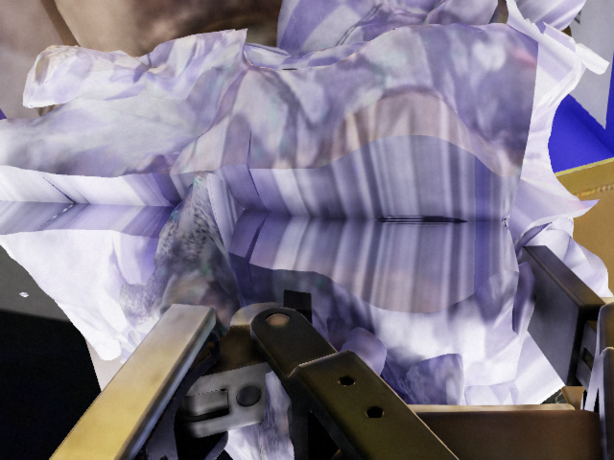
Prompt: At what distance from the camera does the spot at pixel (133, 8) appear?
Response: roughly 0.250 meters

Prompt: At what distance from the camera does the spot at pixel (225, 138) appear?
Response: roughly 0.143 meters

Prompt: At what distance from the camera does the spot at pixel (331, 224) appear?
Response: roughly 0.142 meters

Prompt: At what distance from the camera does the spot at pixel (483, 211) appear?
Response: roughly 0.133 meters

